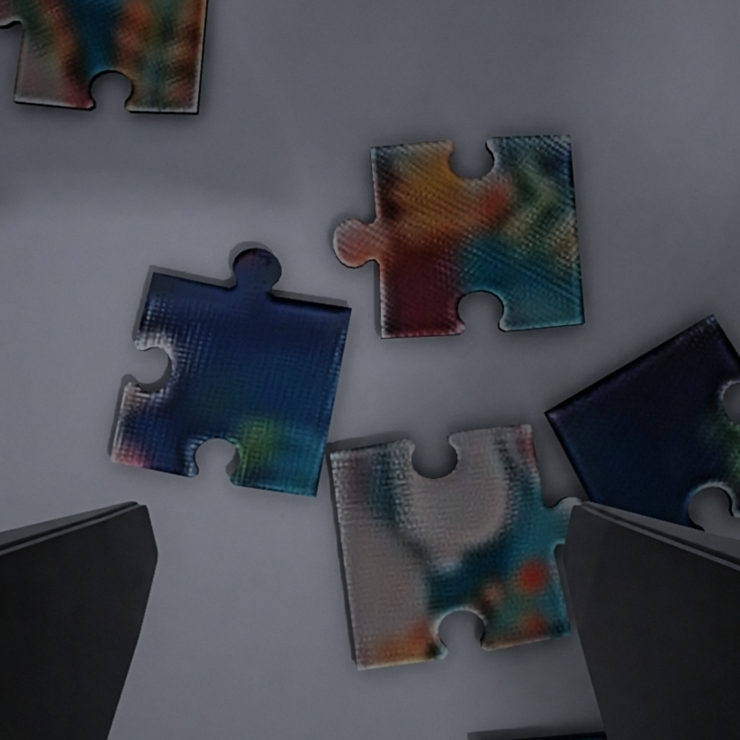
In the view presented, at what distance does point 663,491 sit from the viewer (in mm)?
196

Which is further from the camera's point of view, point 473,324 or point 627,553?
point 473,324

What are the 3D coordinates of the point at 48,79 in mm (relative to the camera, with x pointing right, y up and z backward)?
(-75, 68, -205)

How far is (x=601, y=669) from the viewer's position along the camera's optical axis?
0.361ft

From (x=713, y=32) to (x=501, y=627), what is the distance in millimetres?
148

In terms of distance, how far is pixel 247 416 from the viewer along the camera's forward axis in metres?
0.20

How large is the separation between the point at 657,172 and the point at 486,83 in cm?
4.5

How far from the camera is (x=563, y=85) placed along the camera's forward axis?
208mm

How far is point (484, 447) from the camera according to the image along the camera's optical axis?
0.646ft

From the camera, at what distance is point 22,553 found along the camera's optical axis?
0.08 metres

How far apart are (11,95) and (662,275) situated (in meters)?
0.16

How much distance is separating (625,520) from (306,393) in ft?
0.35

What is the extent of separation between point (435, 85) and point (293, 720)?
0.486ft

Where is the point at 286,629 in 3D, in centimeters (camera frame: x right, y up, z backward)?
(-1.8, -5.7, -19.5)

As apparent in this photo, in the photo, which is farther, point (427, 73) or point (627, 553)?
point (427, 73)

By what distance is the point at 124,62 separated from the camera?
205mm

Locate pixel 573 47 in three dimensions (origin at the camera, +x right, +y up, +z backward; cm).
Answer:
(4.8, 7.7, -20.9)

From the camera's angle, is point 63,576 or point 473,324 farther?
point 473,324

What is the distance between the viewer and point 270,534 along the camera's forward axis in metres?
0.20

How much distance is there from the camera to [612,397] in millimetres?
198

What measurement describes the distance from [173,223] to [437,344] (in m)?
0.07
